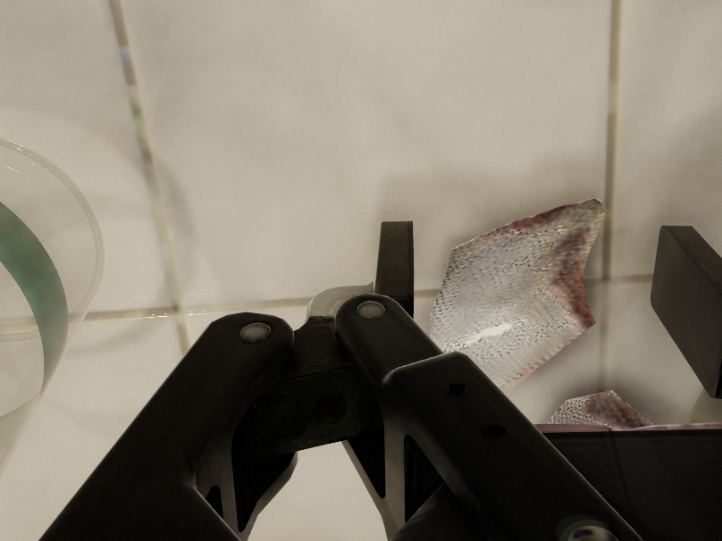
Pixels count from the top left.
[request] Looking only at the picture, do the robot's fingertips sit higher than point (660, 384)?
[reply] Yes.
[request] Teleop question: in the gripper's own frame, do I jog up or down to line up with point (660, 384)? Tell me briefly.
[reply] Move down.
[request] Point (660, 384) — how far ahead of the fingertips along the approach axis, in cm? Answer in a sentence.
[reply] The fingertips would draw even with point (660, 384) after a forward move of 1.2cm.
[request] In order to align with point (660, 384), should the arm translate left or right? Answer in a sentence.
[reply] The side of the gripper that point (660, 384) is on is the right.
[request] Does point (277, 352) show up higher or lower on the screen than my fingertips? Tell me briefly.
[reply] In the shot, point (277, 352) appears lower than the fingertips.
